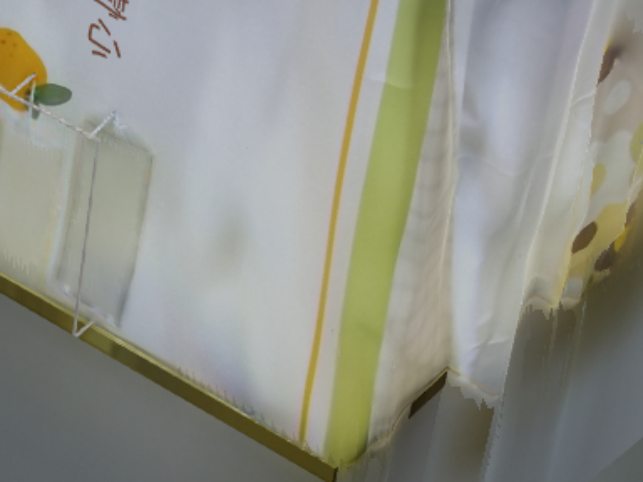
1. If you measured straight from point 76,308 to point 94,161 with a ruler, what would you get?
Approx. 21cm.
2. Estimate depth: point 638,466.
Approx. 479cm.
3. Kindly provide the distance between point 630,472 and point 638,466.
Approx. 2cm.
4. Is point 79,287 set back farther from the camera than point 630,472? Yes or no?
No.
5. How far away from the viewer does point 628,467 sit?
Approx. 479cm.
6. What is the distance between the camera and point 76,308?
Approx. 369cm.
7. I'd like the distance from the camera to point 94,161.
Approx. 356cm.
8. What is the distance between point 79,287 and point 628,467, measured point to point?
Approx. 134cm.
